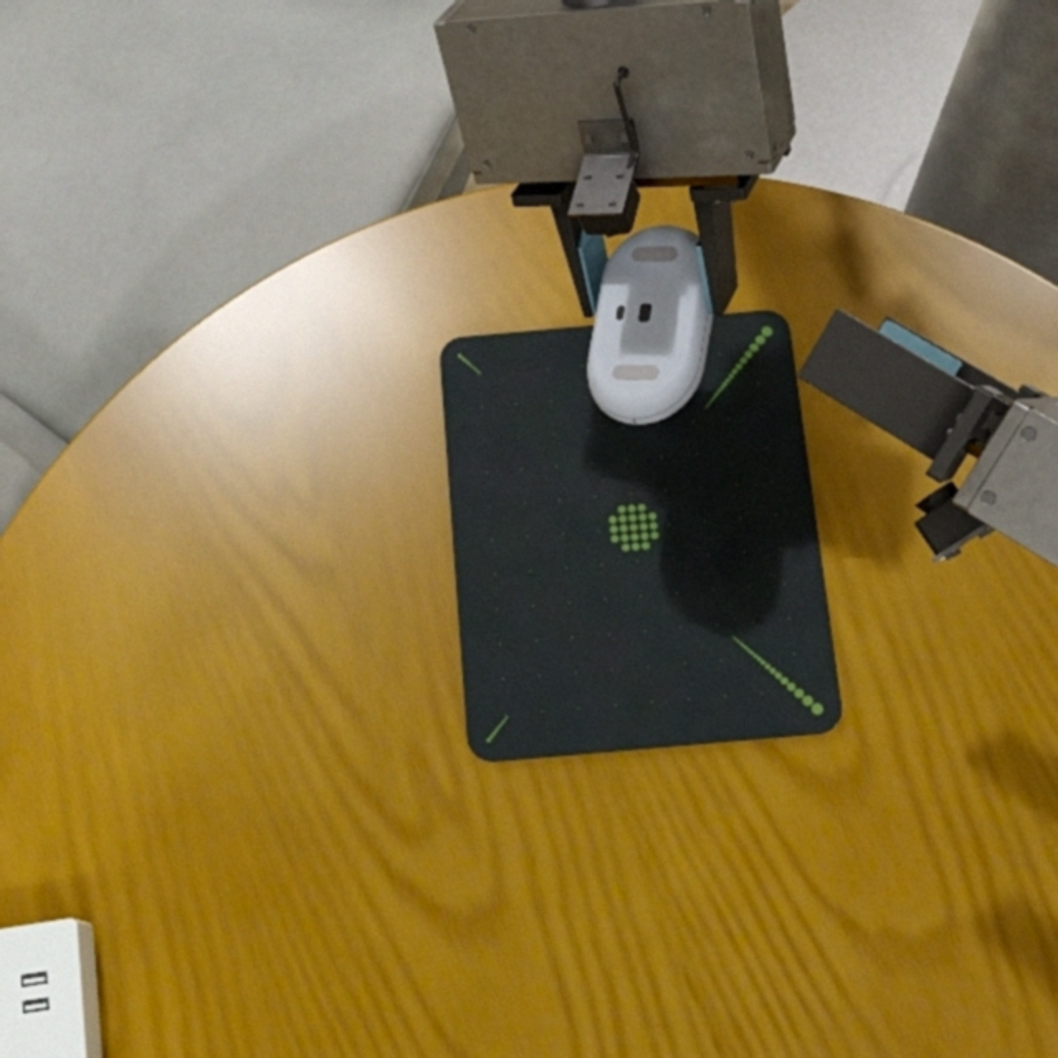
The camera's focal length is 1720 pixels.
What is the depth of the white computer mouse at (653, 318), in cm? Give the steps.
Physical size ≈ 10.5 cm
Endpoints: (636, 424), (669, 224)
Size in the image = √((669 − 636)² + (424 − 224)²) = 203 px
Distance from the camera = focal length × physical size ÷ size in the image = 1720 × 10.5 ÷ 203 = 89.0 cm
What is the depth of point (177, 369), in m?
1.005
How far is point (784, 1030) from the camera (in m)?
0.886
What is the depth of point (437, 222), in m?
1.027
